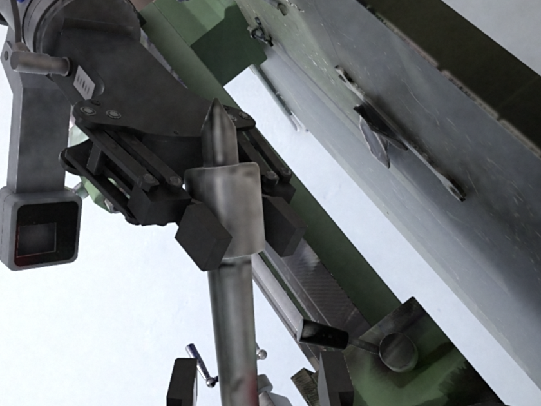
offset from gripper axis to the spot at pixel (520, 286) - Right 21.6 cm / down 12.4 cm.
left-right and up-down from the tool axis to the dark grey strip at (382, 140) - Right 11.5 cm / down 2.8 cm.
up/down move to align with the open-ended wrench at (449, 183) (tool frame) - Down 2.8 cm.
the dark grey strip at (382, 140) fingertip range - 36.5 cm.
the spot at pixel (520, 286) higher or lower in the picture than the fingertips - Higher.
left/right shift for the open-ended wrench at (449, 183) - Right 14.2 cm.
